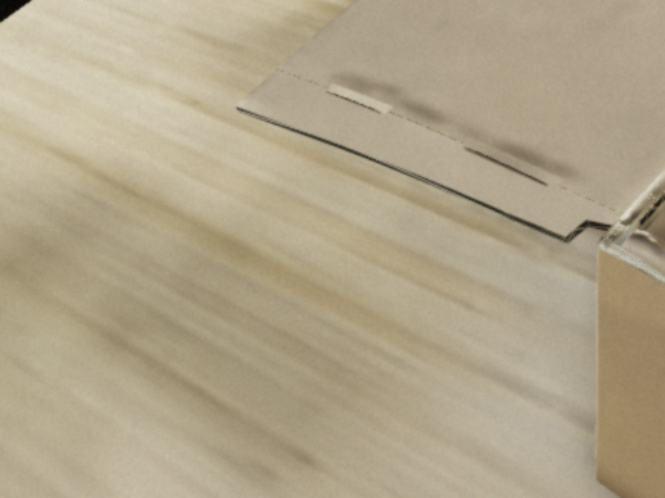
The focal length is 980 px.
Question: Is the camera more than 10 cm away from the spot at pixel (656, 136)? Write 1 for yes and 0 for no.
Answer: 1

Question: I want to know how far the spot at pixel (240, 87) is from the camera.
Answer: Approx. 44.2 cm

Question: what is distance of the spot at pixel (647, 191) to the camera
Answer: Approx. 22.4 cm

Question: Of the two, the spot at pixel (482, 229) and the spot at pixel (75, 136), which is closest to the camera?
Answer: The spot at pixel (482, 229)

Question: Given 66 cm, is the spot at pixel (596, 237) nearer the camera than that? Write 1 for yes and 0 for no.
Answer: 1

Question: Report the depth value at the spot at pixel (130, 339).
Answer: Approx. 36.0 cm

